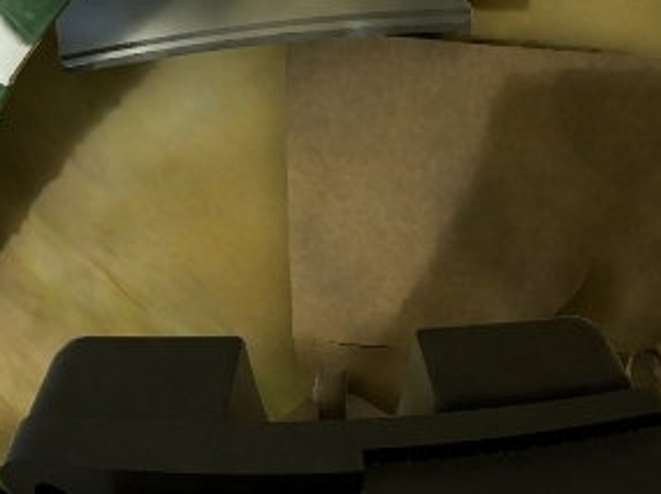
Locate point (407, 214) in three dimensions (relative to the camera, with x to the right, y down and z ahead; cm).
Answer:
(1.8, -0.7, 12.7)

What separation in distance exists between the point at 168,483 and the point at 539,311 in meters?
0.109

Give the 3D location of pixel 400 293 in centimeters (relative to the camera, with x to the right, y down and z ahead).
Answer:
(1.7, 1.2, 13.7)

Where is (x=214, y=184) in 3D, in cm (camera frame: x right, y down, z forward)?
(-2.9, -1.6, 13.8)

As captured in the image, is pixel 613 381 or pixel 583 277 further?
pixel 583 277

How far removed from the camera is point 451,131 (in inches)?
4.64

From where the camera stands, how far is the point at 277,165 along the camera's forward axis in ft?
0.438

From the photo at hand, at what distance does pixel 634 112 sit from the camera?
0.369 ft

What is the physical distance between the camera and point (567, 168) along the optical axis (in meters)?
0.118

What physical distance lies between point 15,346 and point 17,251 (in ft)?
0.142

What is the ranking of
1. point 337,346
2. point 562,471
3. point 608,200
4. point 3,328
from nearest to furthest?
1. point 562,471
2. point 608,200
3. point 337,346
4. point 3,328

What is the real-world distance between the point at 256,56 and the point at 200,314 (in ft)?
0.248

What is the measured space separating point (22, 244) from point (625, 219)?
0.173 metres

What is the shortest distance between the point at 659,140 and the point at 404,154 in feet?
0.206

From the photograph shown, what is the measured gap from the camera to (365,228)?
13.1cm

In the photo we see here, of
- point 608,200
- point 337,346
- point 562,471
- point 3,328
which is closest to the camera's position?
point 562,471

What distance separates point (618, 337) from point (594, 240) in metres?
0.031

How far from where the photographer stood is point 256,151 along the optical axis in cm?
13.2

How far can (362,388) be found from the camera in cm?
15.5

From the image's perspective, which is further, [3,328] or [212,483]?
[3,328]

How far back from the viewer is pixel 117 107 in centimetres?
13.1

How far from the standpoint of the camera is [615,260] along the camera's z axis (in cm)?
13.1

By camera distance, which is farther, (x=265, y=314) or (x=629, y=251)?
(x=265, y=314)
